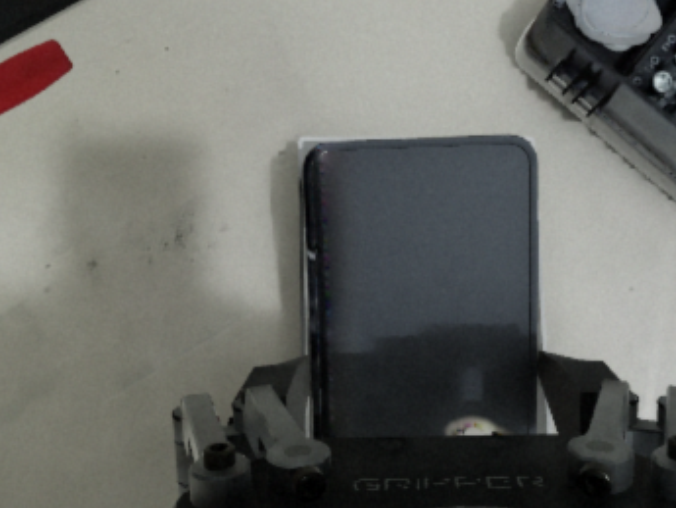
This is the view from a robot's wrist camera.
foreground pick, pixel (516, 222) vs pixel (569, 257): pixel (516, 222)
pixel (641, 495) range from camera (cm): 11.4
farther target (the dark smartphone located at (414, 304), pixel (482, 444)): dark smartphone located at (414, 304)
